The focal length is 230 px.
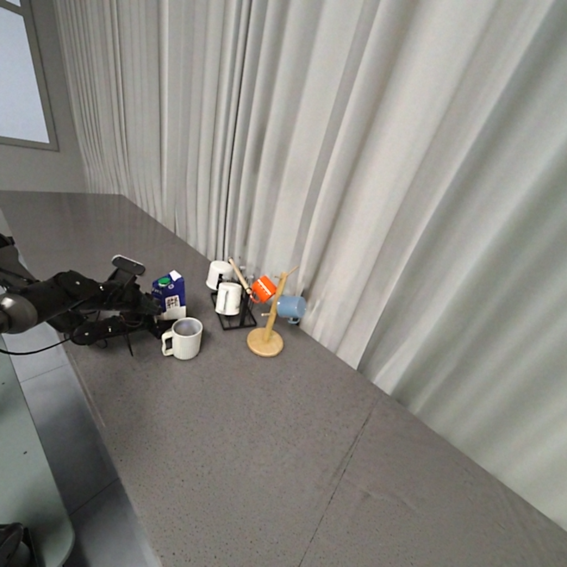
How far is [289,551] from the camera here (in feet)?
1.355

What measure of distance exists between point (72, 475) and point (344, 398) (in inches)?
49.98

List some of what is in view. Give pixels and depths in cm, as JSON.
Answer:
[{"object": "orange mug", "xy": [266, 287], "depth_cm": 73.4}, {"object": "blue mug", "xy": [289, 302], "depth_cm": 69.1}, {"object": "white ribbed mug", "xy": [227, 301], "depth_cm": 78.5}, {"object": "black wire cup rack", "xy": [249, 277], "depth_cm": 89.0}, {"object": "wooden mug tree", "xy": [268, 342], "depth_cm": 82.3}]

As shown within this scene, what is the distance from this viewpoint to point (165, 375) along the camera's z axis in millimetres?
635

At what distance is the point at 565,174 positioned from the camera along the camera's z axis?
17.34 inches

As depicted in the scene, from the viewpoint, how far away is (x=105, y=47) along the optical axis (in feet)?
4.718

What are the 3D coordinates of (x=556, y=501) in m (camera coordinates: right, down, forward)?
(0.646, 0.516, 0.548)

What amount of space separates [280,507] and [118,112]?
2216 mm

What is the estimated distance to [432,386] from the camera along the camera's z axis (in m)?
0.701

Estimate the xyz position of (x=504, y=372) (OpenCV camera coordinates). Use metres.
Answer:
(0.542, 0.218, 0.569)

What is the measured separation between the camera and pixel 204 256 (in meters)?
1.281

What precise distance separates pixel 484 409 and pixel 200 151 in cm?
139.2

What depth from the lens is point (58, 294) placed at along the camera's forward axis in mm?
360

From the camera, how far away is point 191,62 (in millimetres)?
1009

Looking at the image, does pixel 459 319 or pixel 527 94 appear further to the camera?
pixel 459 319

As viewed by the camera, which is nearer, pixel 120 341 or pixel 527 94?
pixel 527 94

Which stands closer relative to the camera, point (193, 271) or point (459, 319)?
point (459, 319)

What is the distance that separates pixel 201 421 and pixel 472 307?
73.5 centimetres
